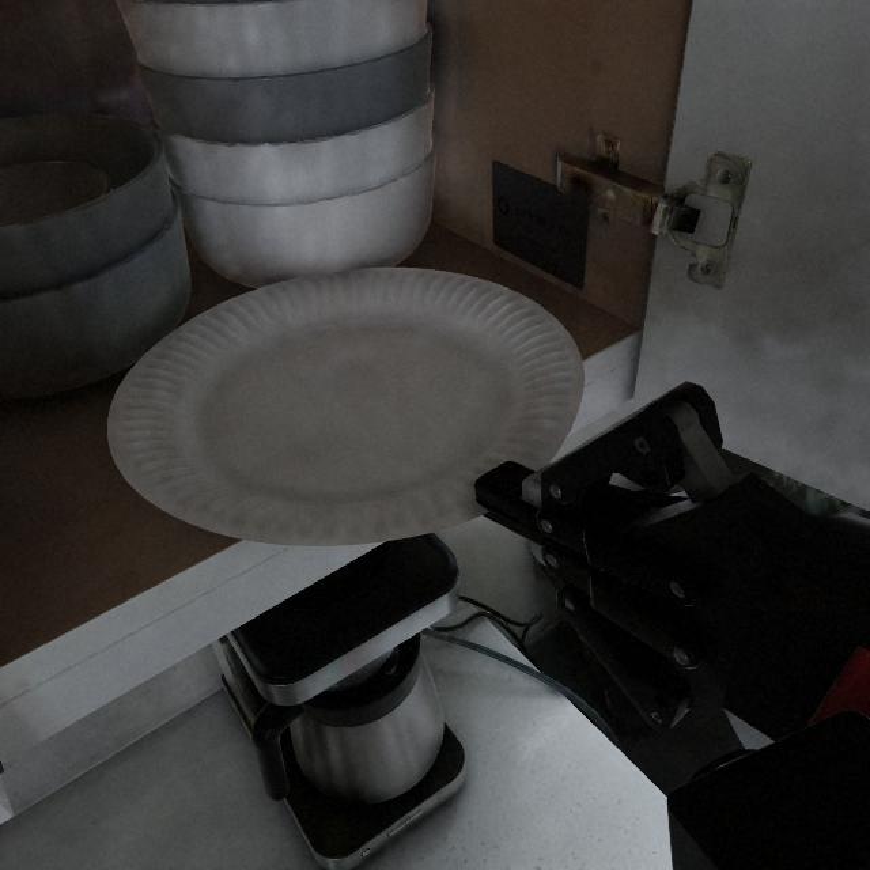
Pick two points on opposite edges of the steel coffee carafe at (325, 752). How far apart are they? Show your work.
True size ~ 17.7 cm
Edges: (262, 782), (438, 700)
Size in the image = sqrt((438 - 262)**2 + (782 - 700)**2) = 194 px
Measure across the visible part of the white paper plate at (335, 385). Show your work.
True size ~ 21.9 cm
Edges: (107, 429), (584, 386)
Size in the image = sqrt((584 - 107)**2 + (429 - 386)**2) = 479 px
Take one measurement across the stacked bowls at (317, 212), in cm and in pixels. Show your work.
True size ~ 15.2 cm
Edges: (187, 231), (432, 197)
Size in the image = sqrt((432 - 187)**2 + (231 - 197)**2) = 247 px
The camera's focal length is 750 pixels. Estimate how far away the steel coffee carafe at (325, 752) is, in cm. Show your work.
Depth = focal length * true size / size in the image = 750 * 17.7 / 194 = 68.4 cm
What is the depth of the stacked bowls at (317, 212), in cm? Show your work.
Depth = focal length * true size / size in the image = 750 * 15.2 / 247 = 46.2 cm
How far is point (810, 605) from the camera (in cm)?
17.8
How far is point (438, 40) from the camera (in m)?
0.466
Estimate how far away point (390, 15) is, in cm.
38.6
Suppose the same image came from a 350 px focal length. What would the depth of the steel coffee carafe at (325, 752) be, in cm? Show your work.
Depth = focal length * true size / size in the image = 350 * 17.7 / 194 = 31.9 cm
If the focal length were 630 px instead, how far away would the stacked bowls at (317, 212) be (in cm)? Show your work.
Depth = focal length * true size / size in the image = 630 * 15.2 / 247 = 38.8 cm
